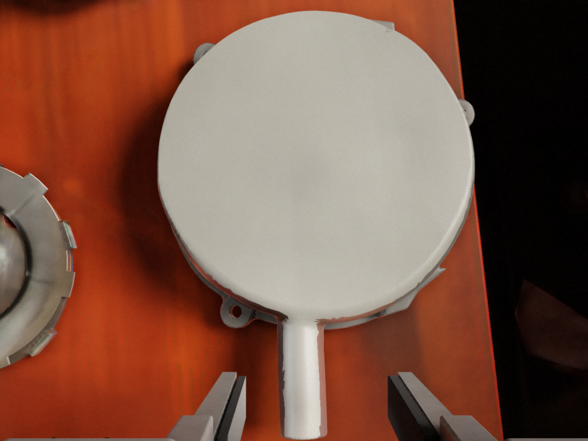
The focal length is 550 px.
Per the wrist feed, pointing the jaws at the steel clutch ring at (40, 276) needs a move up.
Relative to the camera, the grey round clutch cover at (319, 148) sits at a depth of 19.9 centimetres.
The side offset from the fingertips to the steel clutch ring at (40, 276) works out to 11.0 centimetres to the left.
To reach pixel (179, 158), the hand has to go left.
